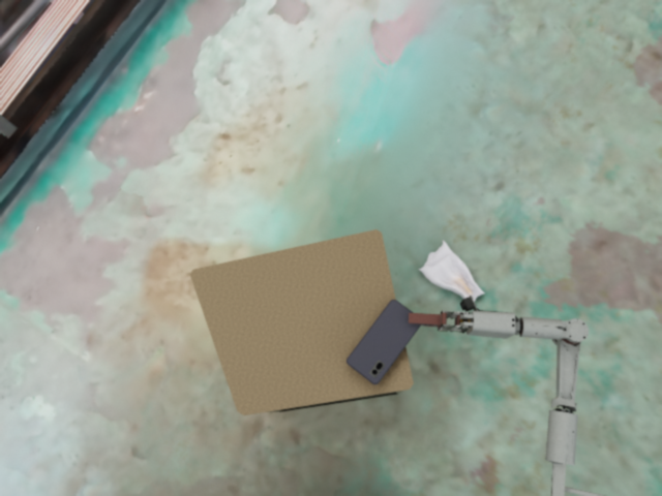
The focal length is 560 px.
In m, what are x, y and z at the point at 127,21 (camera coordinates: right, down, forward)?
(-0.714, -0.798, 1.966)

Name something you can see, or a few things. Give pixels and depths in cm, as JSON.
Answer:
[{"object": "smartphone", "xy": [378, 352], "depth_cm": 113.0}, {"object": "white rag", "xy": [451, 268], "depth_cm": 171.0}]

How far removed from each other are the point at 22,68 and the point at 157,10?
615 millimetres

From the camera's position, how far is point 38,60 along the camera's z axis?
165.3 cm

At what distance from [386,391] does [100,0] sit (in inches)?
63.77

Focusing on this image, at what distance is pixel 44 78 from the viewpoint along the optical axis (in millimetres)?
1826

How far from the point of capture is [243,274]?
1.229m

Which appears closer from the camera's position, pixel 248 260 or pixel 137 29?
pixel 248 260

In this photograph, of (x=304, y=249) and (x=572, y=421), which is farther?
(x=304, y=249)

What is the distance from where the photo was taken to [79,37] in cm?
187.0

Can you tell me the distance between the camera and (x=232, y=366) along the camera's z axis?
117.5 cm

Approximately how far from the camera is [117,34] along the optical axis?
195.3cm

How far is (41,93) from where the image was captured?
185.3cm

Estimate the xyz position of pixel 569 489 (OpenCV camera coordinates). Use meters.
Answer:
(0.447, 0.453, 1.049)

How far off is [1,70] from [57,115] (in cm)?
24.8

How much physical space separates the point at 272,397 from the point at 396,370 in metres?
0.261

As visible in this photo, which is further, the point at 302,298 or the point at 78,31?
the point at 78,31

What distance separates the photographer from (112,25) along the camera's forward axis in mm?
2048
